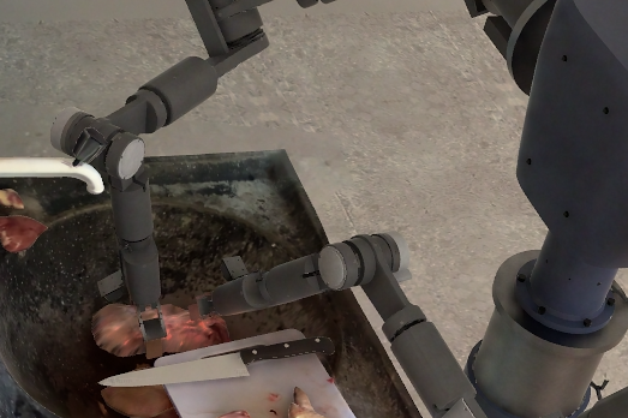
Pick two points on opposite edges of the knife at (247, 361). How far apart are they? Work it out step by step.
Actual size ~ 27.3 cm
Edge pixels: (123, 386), (333, 345)
Apparent size = sqrt((333 - 123)**2 + (386 - 345)**2) = 214 px
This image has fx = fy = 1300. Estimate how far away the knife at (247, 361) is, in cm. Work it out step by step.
Distance = focal length * actual size / apparent size = 1300 * 27.3 / 214 = 165.8 cm
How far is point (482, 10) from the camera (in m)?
1.807
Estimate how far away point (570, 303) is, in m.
1.648
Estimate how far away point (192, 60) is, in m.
1.691
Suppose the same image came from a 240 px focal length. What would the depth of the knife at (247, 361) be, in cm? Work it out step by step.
Distance = focal length * actual size / apparent size = 240 * 27.3 / 214 = 30.6 cm
